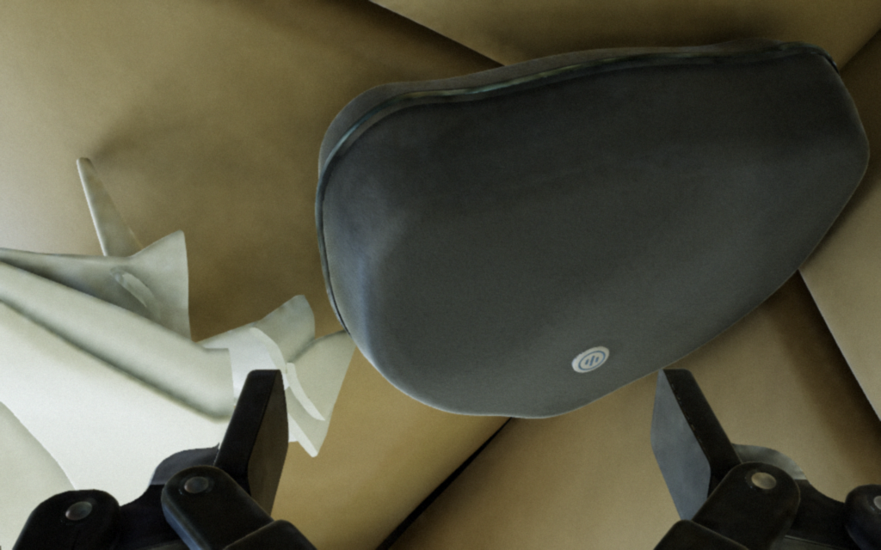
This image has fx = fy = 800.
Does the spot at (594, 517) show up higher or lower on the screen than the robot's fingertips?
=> Lower
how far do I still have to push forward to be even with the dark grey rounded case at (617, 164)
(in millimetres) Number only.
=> 148
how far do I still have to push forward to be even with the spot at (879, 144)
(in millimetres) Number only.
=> 227
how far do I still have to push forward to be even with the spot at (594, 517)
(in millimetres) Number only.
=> 223
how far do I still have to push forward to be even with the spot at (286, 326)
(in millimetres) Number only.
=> 152
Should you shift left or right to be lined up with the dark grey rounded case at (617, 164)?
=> right
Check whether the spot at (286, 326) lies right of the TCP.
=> No
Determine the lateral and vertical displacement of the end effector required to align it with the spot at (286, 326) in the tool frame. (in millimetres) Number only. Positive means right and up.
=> (-77, -70)
